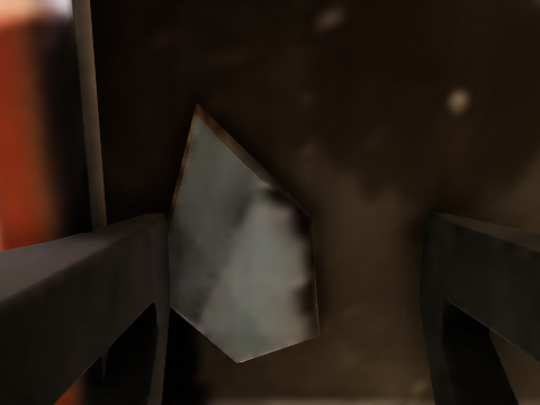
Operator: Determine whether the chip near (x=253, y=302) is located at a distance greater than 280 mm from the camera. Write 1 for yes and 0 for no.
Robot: 0
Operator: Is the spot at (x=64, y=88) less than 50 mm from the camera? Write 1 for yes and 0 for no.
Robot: 0
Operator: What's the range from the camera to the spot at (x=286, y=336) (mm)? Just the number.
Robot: 125
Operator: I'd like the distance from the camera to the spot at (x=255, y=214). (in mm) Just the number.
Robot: 115
